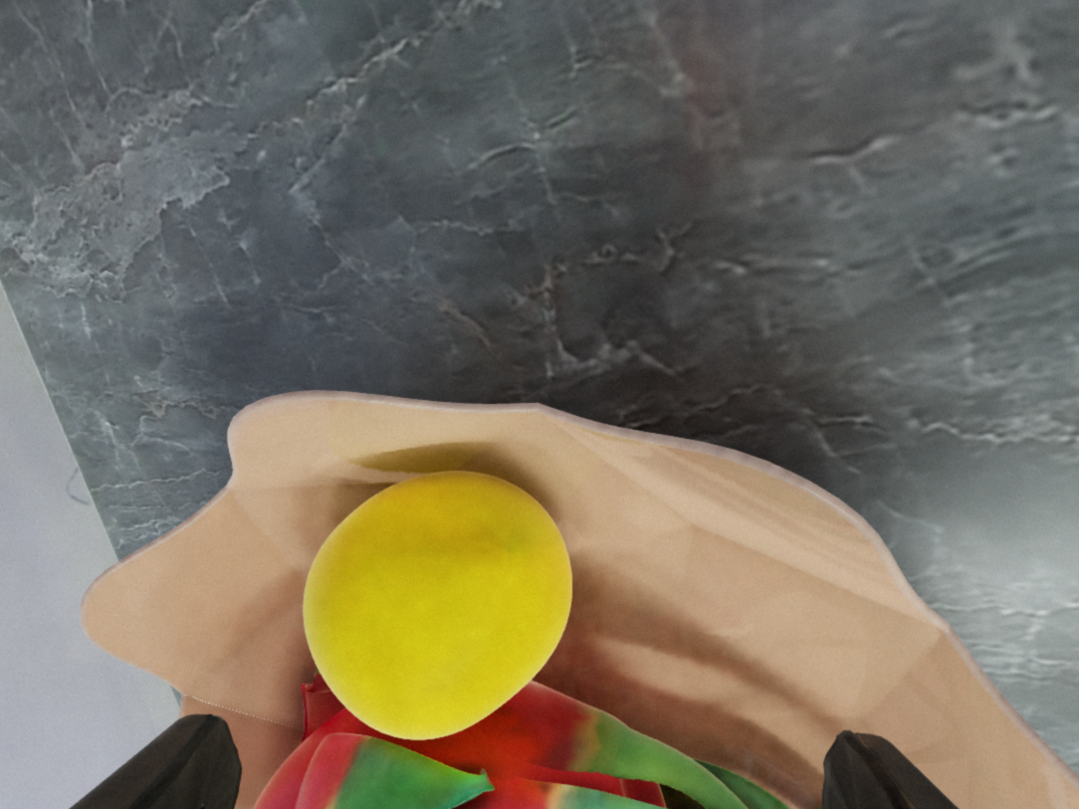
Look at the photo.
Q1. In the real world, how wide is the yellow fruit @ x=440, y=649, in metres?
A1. 0.060 metres.

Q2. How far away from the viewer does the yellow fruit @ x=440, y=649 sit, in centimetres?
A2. 12.9 centimetres.

